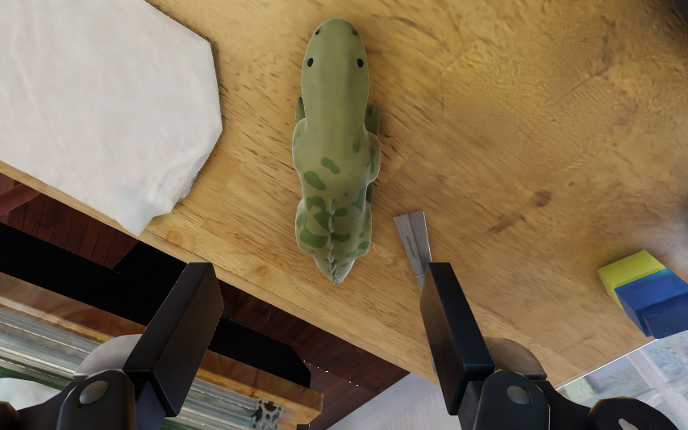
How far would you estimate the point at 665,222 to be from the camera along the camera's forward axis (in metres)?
0.21

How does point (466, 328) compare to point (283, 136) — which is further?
point (283, 136)

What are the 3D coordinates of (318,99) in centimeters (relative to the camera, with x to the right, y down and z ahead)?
(-1.0, -4.8, 13.2)

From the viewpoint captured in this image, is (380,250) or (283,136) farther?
(380,250)

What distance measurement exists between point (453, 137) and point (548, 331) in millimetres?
200

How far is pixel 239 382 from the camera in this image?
41.7 centimetres

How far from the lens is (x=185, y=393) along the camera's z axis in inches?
3.36

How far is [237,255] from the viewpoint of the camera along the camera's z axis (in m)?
0.24

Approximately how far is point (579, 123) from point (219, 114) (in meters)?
0.20

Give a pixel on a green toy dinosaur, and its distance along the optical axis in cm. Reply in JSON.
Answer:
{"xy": [329, 173], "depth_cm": 14.0}

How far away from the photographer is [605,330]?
0.884 ft

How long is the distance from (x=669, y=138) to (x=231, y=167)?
257 millimetres

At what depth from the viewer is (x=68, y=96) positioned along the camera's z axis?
6.99 inches

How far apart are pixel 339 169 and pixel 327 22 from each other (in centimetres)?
6.1

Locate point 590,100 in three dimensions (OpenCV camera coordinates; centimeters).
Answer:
(13.4, -6.2, 17.2)

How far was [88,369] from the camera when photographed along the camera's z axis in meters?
0.07

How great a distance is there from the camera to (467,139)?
0.19m

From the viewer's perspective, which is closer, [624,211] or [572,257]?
[624,211]

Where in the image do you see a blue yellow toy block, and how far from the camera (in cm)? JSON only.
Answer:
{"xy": [647, 300], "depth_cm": 20.1}

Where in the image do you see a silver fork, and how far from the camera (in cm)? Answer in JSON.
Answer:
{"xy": [418, 232], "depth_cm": 22.0}
